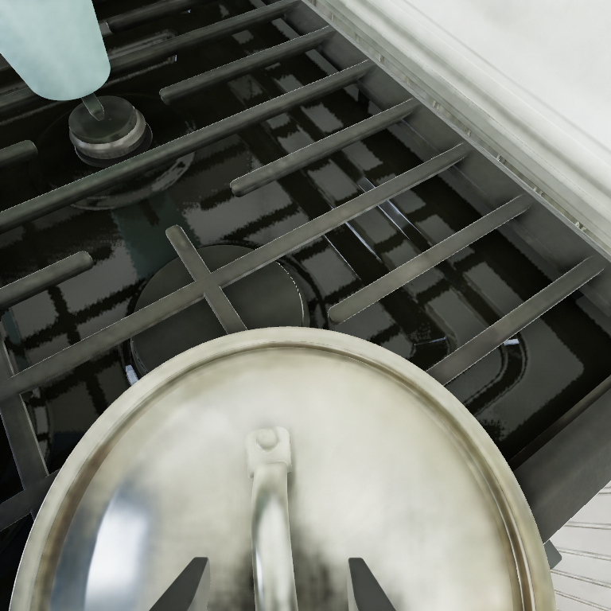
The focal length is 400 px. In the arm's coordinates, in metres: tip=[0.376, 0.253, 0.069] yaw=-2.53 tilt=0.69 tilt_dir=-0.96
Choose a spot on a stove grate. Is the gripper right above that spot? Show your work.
Stove grate: pixel (550, 228)
Where the gripper would land: (283, 559)
Gap right in the image ≈ 0.149 m
Gap up in the image ≈ 0.160 m
Image right, in the arm's axes = (cos(yaw), sin(yaw)) = (cos(-2.53), sin(-2.53)) = (-0.819, -0.574)
Image up, in the arm's axes = (-sin(yaw), cos(yaw)) = (0.574, -0.819)
Move = gap right × image right + gap up × image up = 0.149 × (-0.819, -0.574) + 0.160 × (0.574, -0.819) = (-0.030, -0.217) m
Target = tip + move = (0.376, 0.253) + (-0.030, -0.217) = (0.346, 0.036) m
Length of the move = √((-0.030)² + (-0.217)²) = 0.219 m
Lined up (within 0.02 m)? 0.219 ≥ 0.02, so no
